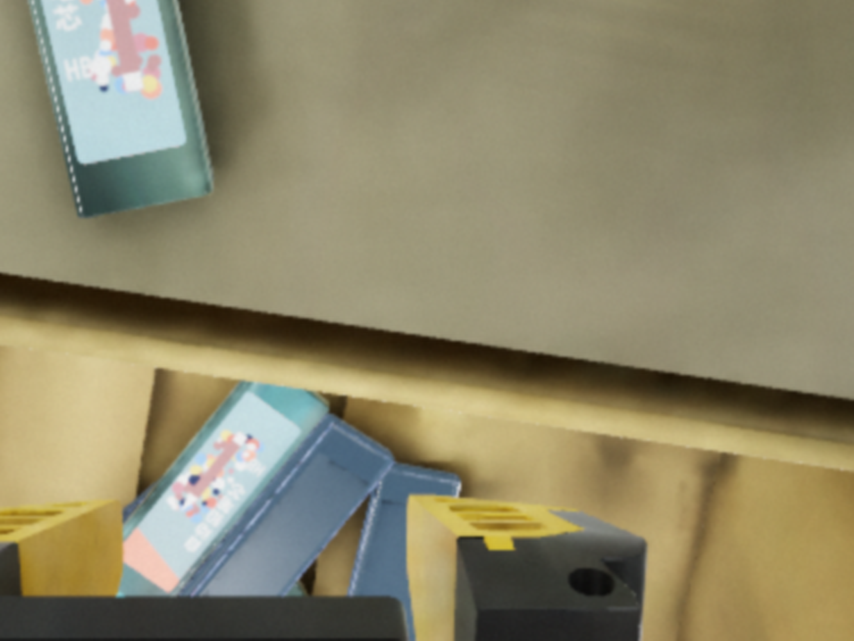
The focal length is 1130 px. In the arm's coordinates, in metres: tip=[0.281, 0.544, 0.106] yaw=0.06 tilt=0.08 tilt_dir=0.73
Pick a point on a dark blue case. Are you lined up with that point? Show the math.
Dark blue case: at (310, 476)
Where the gripper would land: (266, 289)
Gap right in the image ≈ 0.014 m
Gap up in the image ≈ -0.060 m
Image right, in the arm's axes = (cos(yaw), sin(yaw)) = (cos(0.06), sin(0.06)) = (0.998, 0.060)
Image up, in the arm's axes = (-sin(yaw), cos(yaw)) = (-0.060, 0.998)
Move = gap right · image right + gap up · image up = 0.014 · (0.998, 0.060) + (-0.060) · (-0.060, 0.998) = (0.018, -0.059) m
Target = tip + move = (0.281, 0.544) + (0.018, -0.059) = (0.299, 0.485) m
Distance to move = √(0.018² + (-0.059)²) = 0.062 m
Lined up (within 0.02 m)? 0.062 ≥ 0.02, so no
